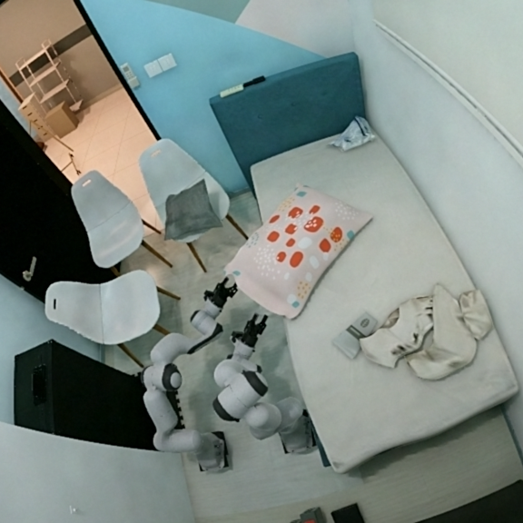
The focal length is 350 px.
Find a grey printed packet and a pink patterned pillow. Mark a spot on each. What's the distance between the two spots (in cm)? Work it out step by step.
Grey printed packet: pixel (350, 344), depth: about 149.5 cm
Pink patterned pillow: pixel (319, 225), depth: about 167.9 cm
Offset in the image plane: about 55.1 cm
Depth offset = 167.9 - 149.5 = 18.4 cm
Distance = sqrt(offset in the image plane^2 + depth offset^2) = sqrt(55.1^2 + 18.4^2) = 58.1 cm
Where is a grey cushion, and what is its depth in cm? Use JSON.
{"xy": [196, 209], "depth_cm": 196.3}
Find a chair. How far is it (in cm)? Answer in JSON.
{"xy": [103, 203], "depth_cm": 222.8}
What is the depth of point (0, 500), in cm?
58.7
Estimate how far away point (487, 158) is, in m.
1.080
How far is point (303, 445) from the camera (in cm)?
158.8
